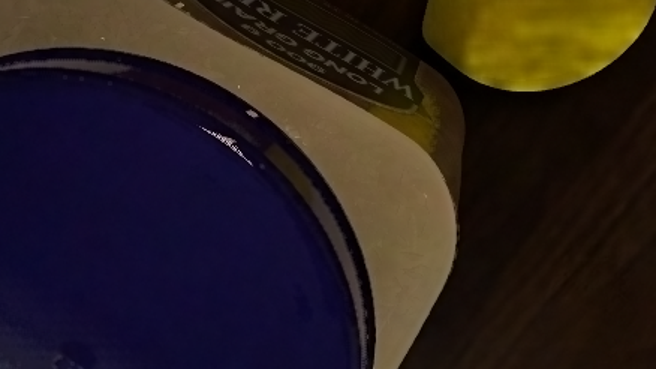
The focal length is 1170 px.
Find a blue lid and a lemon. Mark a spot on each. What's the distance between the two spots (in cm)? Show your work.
Blue lid: pixel (119, 261), depth ≈ 18.2 cm
Lemon: pixel (512, 27), depth ≈ 27.6 cm
Gap across the image ≈ 9.0 cm
Depth gap = 27.6 − 18.2 = 9.4 cm
Distance = √(gap across the image² + depth gap²) = √(9.0² + 9.4²) = 13.0 cm
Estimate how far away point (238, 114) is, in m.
0.186
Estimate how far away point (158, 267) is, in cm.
18.3
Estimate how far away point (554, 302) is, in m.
0.349
